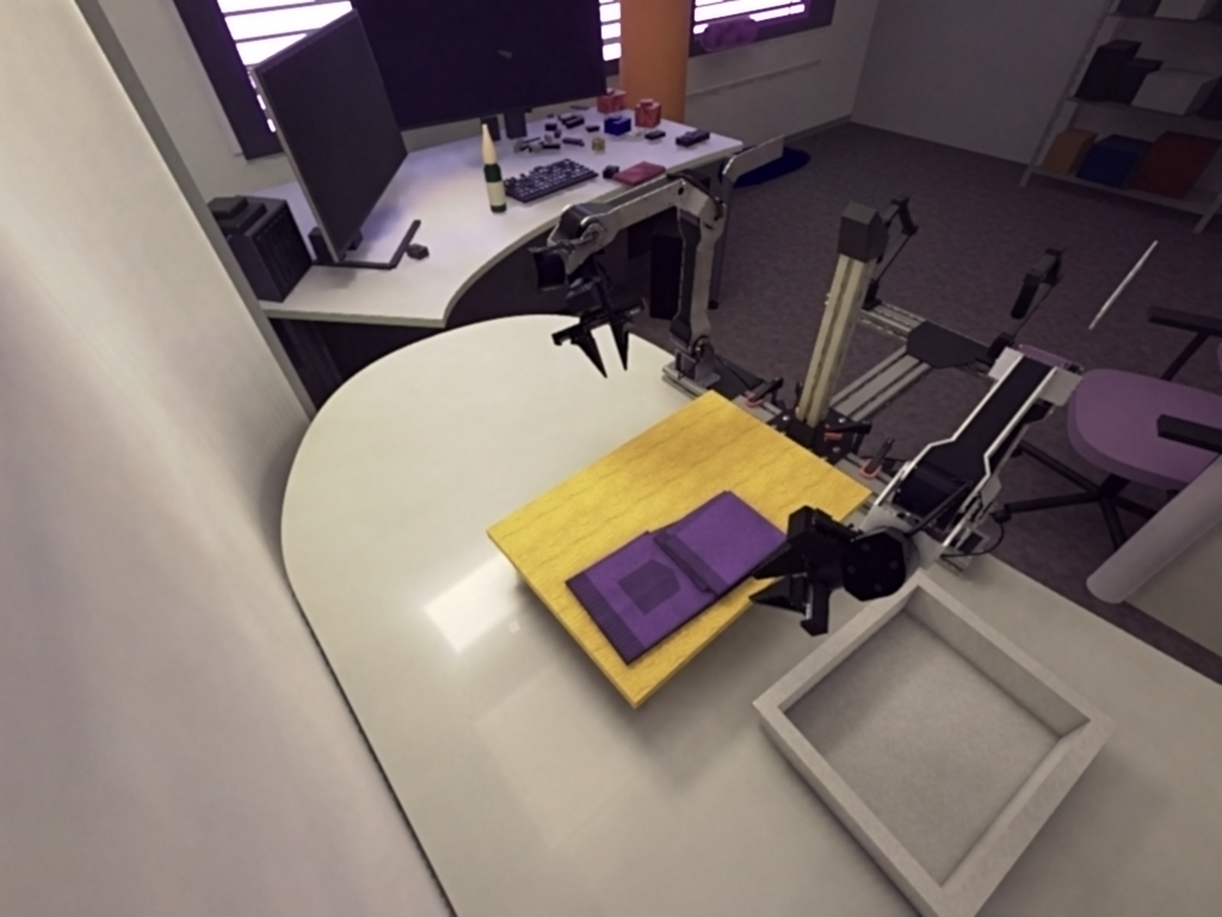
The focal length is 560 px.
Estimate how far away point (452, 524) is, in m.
1.036
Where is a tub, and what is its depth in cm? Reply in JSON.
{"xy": [911, 740], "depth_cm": 75.1}
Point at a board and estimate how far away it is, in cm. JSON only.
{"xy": [684, 450], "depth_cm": 100.7}
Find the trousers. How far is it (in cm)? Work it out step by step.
Pixel: (696, 567)
Edges: (655, 530), (709, 607)
Size in pixels = √((709 - 655)² + (607 - 530)²) = 94 px
Physical size ≈ 14.7 cm
Distance from the camera = focal length × physical size / size in pixels = 560 × 14.7 / 94 = 87.6 cm
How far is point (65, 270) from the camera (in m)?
0.695
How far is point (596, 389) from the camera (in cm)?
129.8
